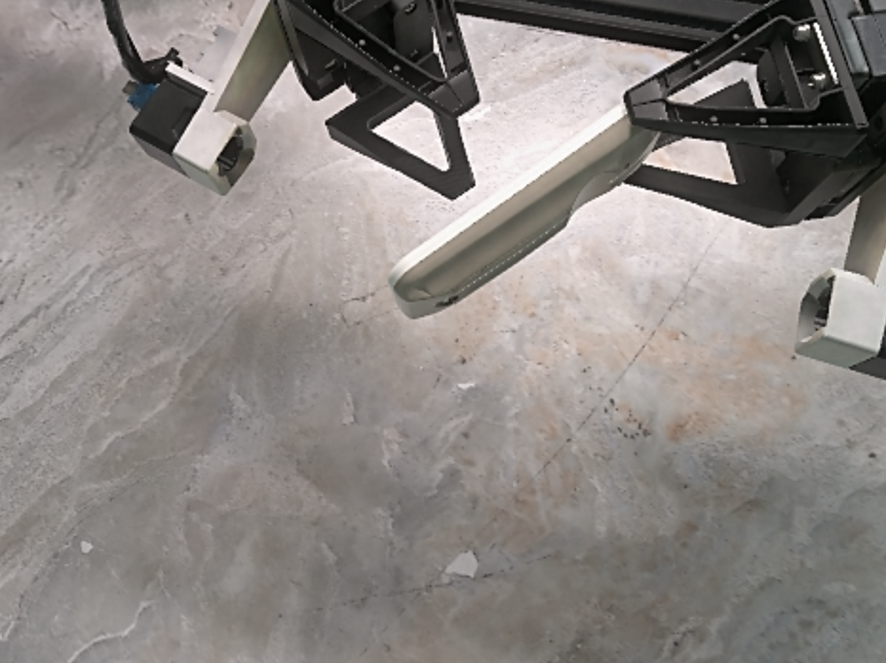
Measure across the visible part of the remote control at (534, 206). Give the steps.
Physical size ~ 12.0 cm
Endpoints: (397, 304), (644, 128)
Apparent size = sqrt((644 - 397)**2 + (304 - 128)**2) = 303 px
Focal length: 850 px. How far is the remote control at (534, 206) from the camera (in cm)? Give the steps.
Distance = focal length * physical size / apparent size = 850 * 12.0 / 303 = 33.7 cm
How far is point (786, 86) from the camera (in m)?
0.33
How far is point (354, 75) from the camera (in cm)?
42.7
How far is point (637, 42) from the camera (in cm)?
66.8
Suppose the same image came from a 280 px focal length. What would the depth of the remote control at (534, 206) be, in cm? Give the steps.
Distance = focal length * physical size / apparent size = 280 * 12.0 / 303 = 11.1 cm
